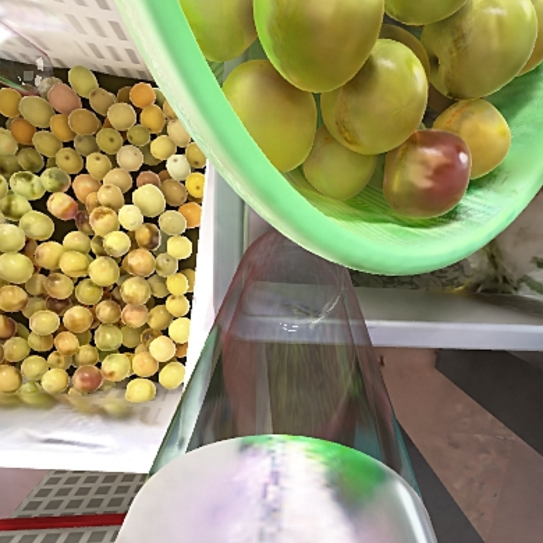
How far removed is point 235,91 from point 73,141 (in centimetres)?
47.8

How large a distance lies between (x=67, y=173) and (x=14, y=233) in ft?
0.375

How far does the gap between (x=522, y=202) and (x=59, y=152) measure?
21.12 inches

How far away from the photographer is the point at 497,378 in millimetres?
796

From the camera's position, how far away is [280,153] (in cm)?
19.0

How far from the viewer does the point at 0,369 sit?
1.730ft

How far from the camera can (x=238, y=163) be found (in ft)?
0.410

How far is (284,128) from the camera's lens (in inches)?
7.19

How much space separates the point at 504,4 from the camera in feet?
0.616

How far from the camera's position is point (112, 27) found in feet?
1.525

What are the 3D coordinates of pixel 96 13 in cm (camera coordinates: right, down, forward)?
(-16.8, -24.6, 44.3)

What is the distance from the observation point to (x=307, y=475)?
0.192 feet

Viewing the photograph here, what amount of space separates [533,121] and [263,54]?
158mm

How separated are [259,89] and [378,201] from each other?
95 mm

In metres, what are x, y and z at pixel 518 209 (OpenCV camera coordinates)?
(0.135, -0.032, 0.217)

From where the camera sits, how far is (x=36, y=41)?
0.518m

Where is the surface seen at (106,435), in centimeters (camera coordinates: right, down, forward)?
(-19.0, 19.3, 46.1)

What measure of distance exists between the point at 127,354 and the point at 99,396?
0.072 meters
